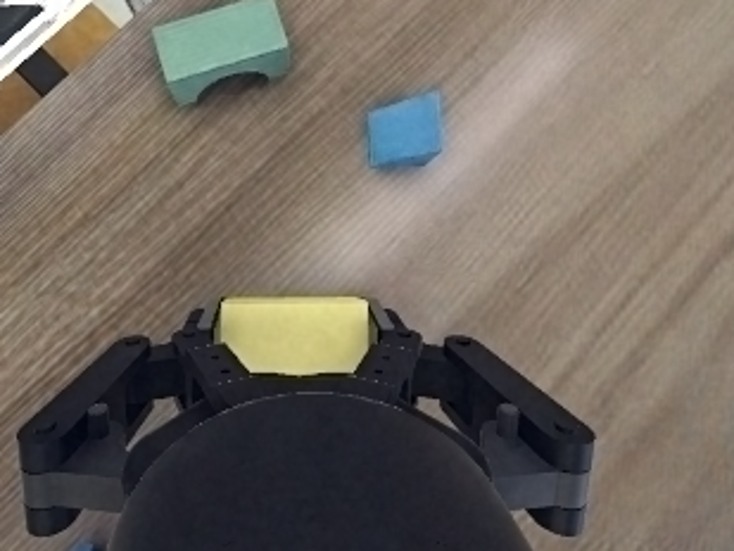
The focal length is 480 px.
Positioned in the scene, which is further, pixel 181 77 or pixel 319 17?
pixel 319 17

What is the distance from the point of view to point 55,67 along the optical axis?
0.669 metres

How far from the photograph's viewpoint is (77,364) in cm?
21.6

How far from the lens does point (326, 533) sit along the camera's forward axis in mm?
57

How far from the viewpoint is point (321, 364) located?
19.3 centimetres

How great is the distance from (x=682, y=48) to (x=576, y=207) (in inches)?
4.30

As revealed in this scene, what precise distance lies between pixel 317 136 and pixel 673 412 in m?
0.219

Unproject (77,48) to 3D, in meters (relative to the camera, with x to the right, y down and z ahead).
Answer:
(-0.507, -0.397, 0.709)

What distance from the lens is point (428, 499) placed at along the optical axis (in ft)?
0.222

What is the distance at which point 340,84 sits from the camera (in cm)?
24.4

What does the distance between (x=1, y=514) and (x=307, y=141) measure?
0.231 meters

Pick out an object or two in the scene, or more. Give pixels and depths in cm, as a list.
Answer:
- blue triangular block [419, 119]: 22.8 cm
- green arch block [205, 58]: 20.0 cm

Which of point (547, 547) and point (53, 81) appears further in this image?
point (53, 81)

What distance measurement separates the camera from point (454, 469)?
0.080m

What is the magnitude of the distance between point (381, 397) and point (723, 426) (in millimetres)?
229

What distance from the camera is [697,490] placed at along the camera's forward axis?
27.3cm

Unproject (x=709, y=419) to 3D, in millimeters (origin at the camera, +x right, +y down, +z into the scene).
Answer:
(158, 65, 275)

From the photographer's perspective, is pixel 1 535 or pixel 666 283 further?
pixel 666 283
